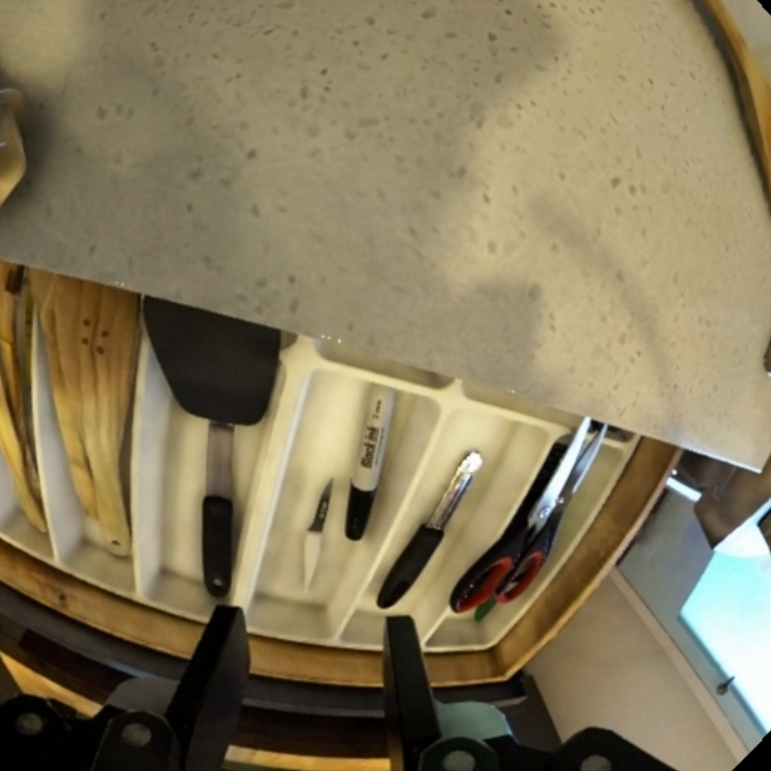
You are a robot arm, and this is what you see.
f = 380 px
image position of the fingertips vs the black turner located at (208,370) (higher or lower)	Lower.
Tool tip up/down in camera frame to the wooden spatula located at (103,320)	Up.
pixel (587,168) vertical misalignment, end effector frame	Up by 0.126 m.
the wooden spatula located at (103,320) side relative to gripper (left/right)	Left.
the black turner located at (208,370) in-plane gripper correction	Left by 0.078 m, then up by 0.056 m.
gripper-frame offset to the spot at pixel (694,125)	Right by 0.144 m, then up by 0.161 m, then forward by 0.015 m.
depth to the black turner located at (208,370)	0.222 m.
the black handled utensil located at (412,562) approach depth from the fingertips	0.221 m.
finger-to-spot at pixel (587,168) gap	0.151 m.
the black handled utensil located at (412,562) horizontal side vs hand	Right.
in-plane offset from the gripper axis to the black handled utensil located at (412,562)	Right by 0.063 m, then down by 0.118 m.
